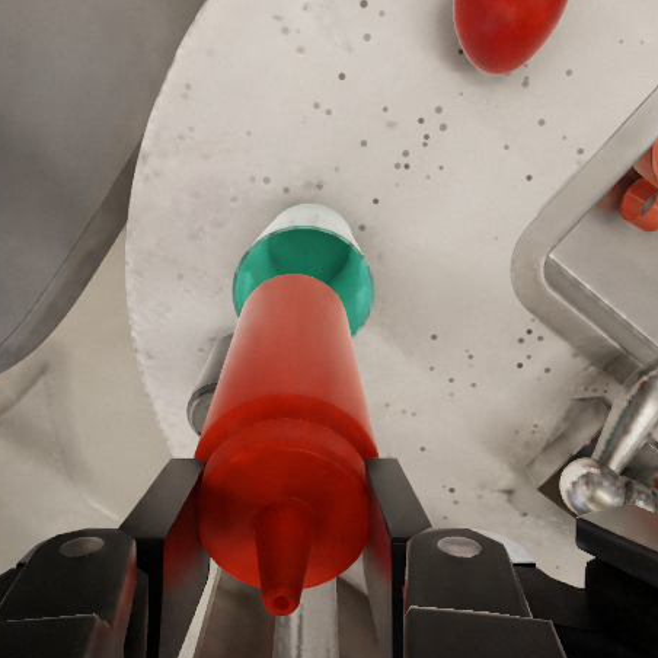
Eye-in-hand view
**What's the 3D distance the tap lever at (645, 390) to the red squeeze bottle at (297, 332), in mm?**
184mm

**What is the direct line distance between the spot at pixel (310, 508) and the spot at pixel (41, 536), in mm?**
1090mm

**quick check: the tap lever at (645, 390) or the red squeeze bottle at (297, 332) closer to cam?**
the red squeeze bottle

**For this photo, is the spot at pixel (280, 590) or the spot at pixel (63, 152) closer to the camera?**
the spot at pixel (280, 590)

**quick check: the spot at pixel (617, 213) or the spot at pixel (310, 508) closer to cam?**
the spot at pixel (310, 508)

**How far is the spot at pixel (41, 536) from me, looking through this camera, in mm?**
1038mm

